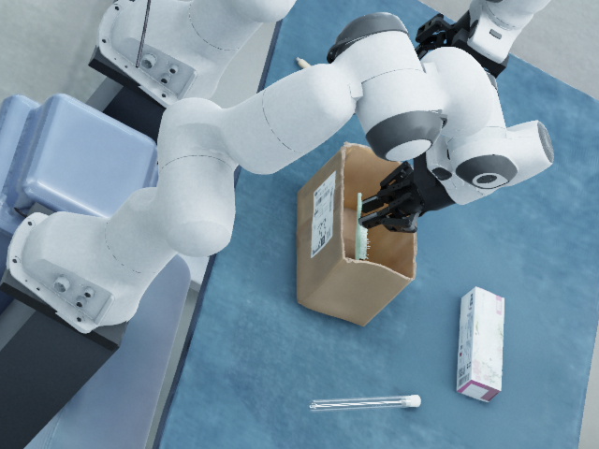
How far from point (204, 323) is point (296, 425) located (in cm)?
21.7

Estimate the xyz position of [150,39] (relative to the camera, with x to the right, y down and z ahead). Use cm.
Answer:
(-24.4, -30.2, 454.4)

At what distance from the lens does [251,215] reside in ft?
15.030

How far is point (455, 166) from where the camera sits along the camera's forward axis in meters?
4.297

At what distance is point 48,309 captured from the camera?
425.2cm

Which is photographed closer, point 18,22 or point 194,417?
point 194,417

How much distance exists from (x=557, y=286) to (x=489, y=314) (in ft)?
0.740

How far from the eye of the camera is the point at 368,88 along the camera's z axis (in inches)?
154.36

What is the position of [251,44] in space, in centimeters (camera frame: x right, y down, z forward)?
(-10.2, -38.0, 586.9)

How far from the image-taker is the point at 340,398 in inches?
176.18

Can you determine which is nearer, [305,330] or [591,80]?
[305,330]

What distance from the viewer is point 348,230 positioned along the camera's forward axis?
183.63 inches

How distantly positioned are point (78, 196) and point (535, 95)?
1071 millimetres

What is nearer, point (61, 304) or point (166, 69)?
point (61, 304)

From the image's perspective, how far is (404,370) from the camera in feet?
15.011

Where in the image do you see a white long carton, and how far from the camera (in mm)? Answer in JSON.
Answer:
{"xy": [472, 344], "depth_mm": 4624}

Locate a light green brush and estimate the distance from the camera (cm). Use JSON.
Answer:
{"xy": [362, 230], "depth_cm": 455.2}

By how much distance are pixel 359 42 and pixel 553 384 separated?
1.013m

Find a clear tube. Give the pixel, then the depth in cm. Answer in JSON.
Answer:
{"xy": [380, 402], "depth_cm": 448.7}

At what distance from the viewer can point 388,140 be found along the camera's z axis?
3.902 meters
